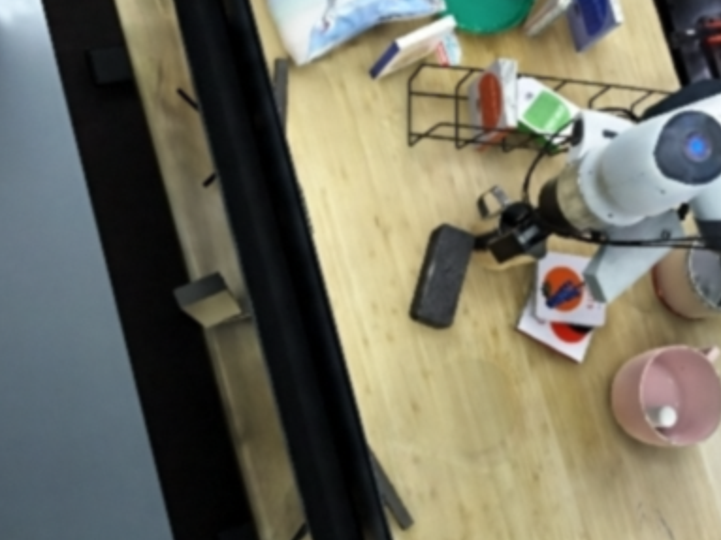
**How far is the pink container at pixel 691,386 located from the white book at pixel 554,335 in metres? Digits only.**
0.20

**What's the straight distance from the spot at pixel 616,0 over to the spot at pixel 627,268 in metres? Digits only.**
0.43

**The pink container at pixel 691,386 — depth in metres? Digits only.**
1.25

